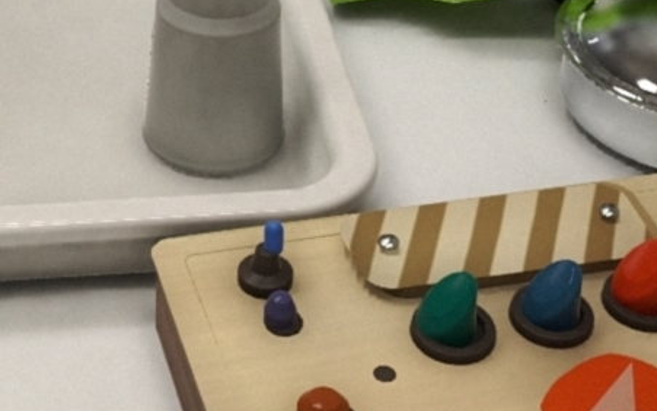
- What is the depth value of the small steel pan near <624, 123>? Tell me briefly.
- It's about 20.8 inches away.
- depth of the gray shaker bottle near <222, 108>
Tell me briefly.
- Its depth is about 19.4 inches.
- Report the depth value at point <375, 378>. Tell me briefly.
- Estimated at 16.0 inches.
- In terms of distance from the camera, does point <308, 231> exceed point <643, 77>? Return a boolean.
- false
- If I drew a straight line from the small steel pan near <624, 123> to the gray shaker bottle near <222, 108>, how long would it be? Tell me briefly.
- Somewhere around 5.3 inches.
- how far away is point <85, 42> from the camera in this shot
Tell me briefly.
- Estimated at 22.2 inches.
